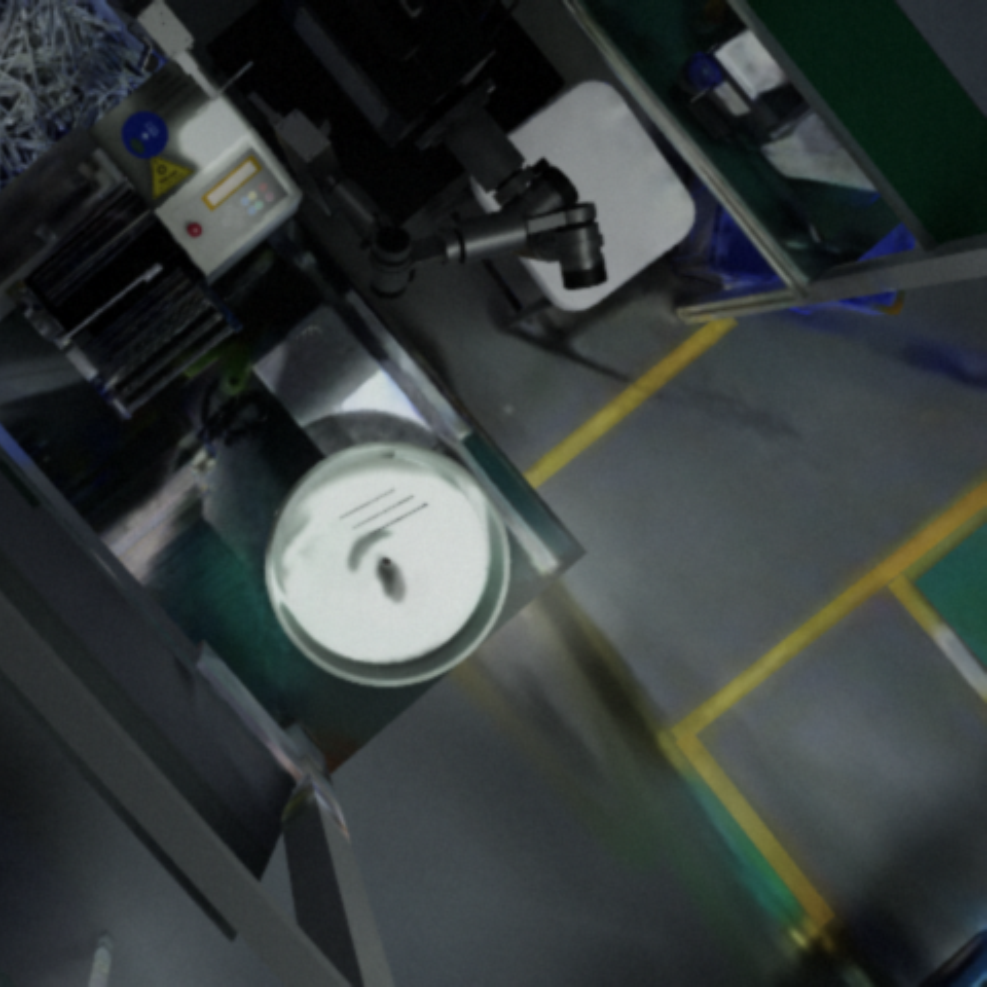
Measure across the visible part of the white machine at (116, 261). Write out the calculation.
True size ≈ 43.5 cm
Opposite edges: (37, 329), (261, 140)
Apparent size = √((261 − 37)² + (329 − 140)²) = 293 px
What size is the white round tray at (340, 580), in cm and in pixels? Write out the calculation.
True size ≈ 40.0 cm
Opposite edges: (387, 442), (387, 686)
Apparent size = 686 − 442 = 244 px
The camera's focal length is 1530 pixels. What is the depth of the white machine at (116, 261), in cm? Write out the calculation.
Distance = focal length × true size ÷ apparent size = 1530 × 43.5 ÷ 293 = 227.2 cm
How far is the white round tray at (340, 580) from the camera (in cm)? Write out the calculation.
Distance = focal length × true size ÷ apparent size = 1530 × 40.0 ÷ 244 = 250.8 cm
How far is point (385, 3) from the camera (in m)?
2.184
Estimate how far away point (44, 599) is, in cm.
197.7
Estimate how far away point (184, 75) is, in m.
2.239
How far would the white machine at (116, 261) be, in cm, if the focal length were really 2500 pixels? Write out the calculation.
Distance = focal length × true size ÷ apparent size = 2500 × 43.5 ÷ 293 = 371.2 cm
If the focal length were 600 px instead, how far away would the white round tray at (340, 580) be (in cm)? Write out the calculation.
Distance = focal length × true size ÷ apparent size = 600 × 40.0 ÷ 244 = 98.4 cm
